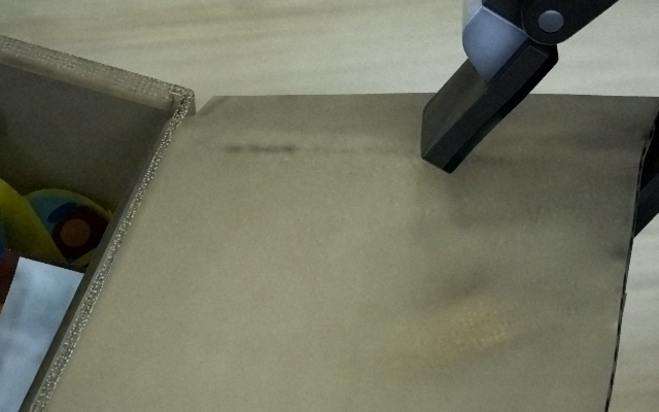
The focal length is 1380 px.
What distance separates the spot at pixel (70, 87) from the camera?

About 38.9cm from the camera.

What distance separates the spot at pixel (389, 7) from the camera?

About 52.7cm from the camera.

What distance separates the spot at pixel (360, 247) from the camera?

About 31.8cm from the camera.

What distance separates the spot at pixel (581, 393) from the camera?

About 27.6cm from the camera.

What distance separates the spot at pixel (259, 321) from the camera?

About 31.6cm from the camera.

What distance separates the spot at pixel (638, 191) from the camera?

About 30.2cm from the camera.

What's the camera depth reading for the spot at pixel (554, 387)?

27.9cm, roughly.

